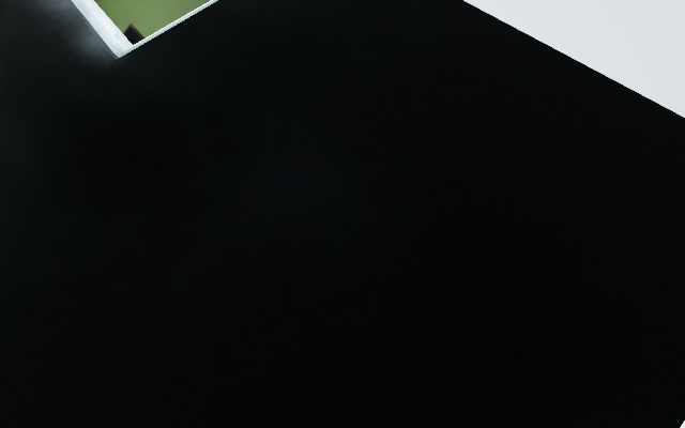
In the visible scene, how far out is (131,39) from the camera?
3.517 ft
